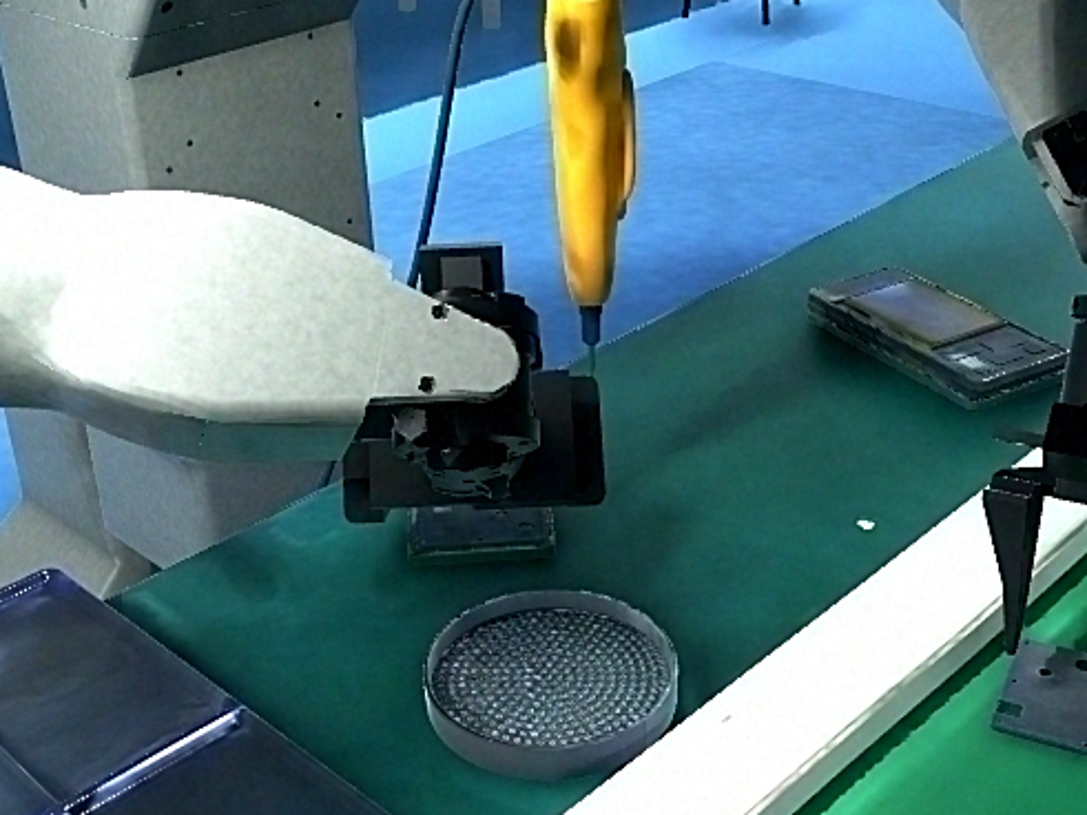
Hey, how wide's the round grey dimpled disc @ (618, 709)? Use centimetres. Answer in JSON.
Answer:
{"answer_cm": 11.8}
Could you figure out which of the round grey dimpled disc @ (618, 709) and the phone housing @ (981, 339) is farther away? Answer in JSON.
Answer:
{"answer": "phone housing"}
